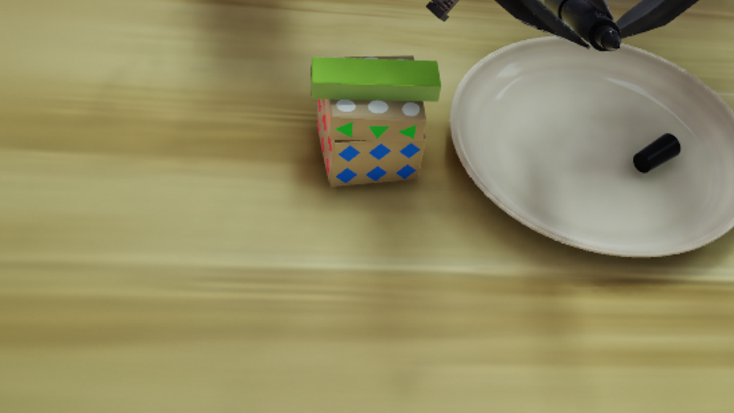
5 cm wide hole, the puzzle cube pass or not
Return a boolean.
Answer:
false
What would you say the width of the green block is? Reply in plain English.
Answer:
The real width of the green block is roughly 2.5 cm.
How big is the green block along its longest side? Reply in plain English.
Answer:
Physically, the green block is about 7.3 cm in length.
